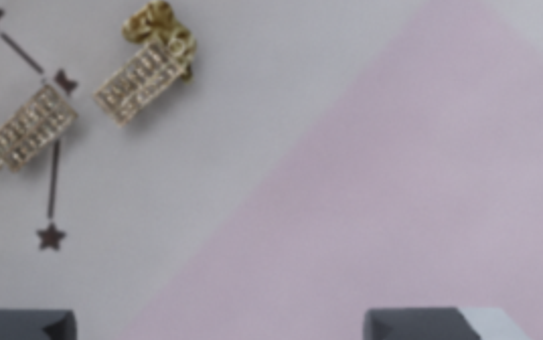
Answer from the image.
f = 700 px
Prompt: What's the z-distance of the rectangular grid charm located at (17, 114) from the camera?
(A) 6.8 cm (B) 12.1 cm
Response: B

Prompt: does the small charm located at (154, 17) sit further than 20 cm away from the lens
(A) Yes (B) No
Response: B

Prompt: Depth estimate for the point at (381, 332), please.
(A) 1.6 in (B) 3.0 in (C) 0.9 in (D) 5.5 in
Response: B

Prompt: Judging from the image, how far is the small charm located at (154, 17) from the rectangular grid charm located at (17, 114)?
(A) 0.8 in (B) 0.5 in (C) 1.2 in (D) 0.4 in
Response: C

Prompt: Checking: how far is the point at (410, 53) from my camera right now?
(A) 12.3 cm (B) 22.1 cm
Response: A

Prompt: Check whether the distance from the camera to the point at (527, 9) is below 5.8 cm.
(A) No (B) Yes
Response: A

